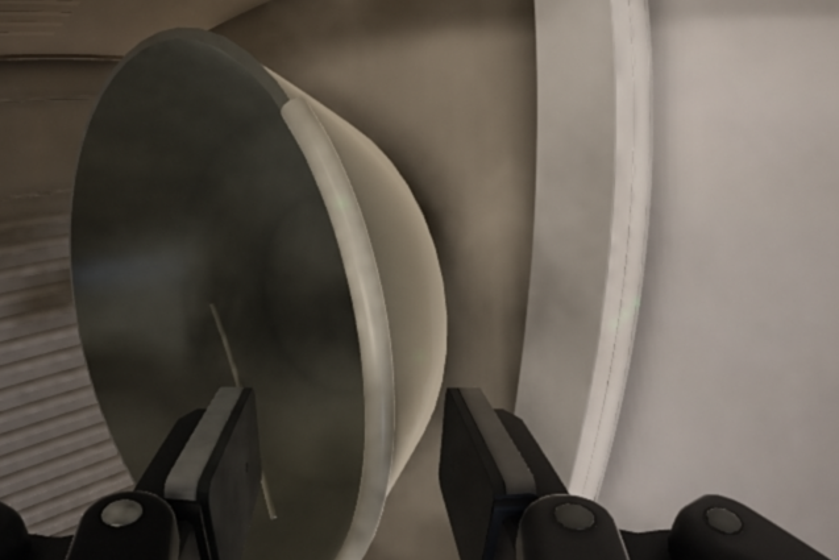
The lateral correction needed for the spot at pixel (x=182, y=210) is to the left.
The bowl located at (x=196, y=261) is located 15 cm from the end effector's fingertips.
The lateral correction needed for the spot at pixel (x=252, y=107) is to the left.
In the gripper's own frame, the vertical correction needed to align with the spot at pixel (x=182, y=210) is 4 cm up.
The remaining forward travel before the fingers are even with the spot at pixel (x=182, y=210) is 12 cm.
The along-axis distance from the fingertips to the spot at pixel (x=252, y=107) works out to 8 cm.
